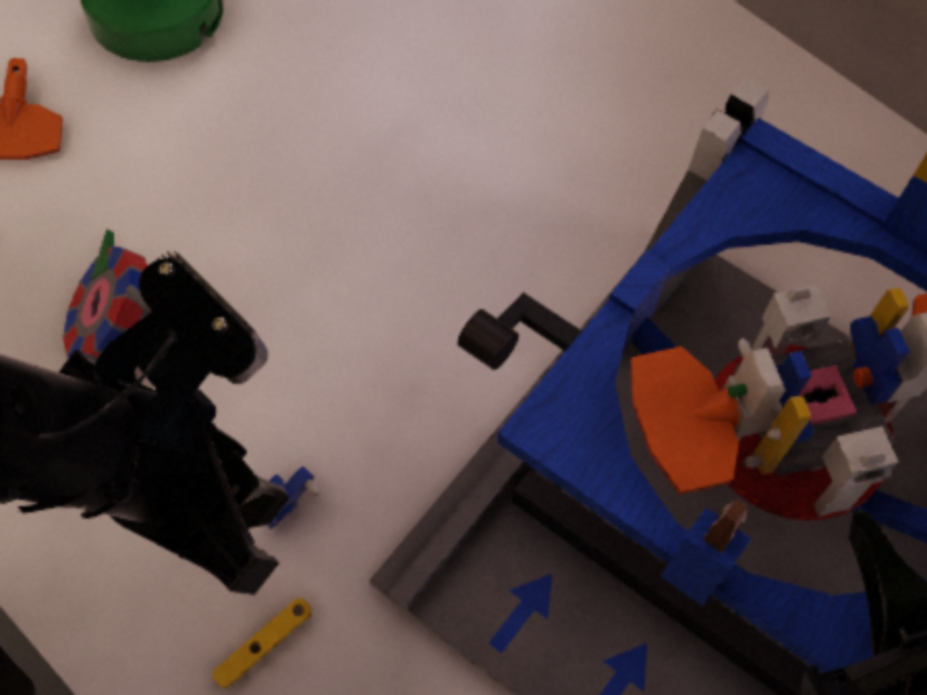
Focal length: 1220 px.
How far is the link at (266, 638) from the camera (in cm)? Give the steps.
Physical size ≈ 7.0 cm
Edges: (217, 682), (307, 603)
Size in pixels = √((307 - 217)² + (682 - 603)²) = 120 px
Distance = focal length × physical size / size in pixels = 1220 × 7.0 / 120 = 71.2 cm
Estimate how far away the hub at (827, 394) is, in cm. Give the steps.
Physical size ≈ 12.2 cm
Edges: (781, 292), (872, 493)
Size in pixels = √((872 - 781)² + (493 - 292)²) = 221 px
Distance = focal length × physical size / size in pixels = 1220 × 12.2 / 221 = 67.3 cm
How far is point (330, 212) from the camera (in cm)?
88.9
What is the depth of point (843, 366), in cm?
65.5
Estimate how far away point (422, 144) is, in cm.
91.9
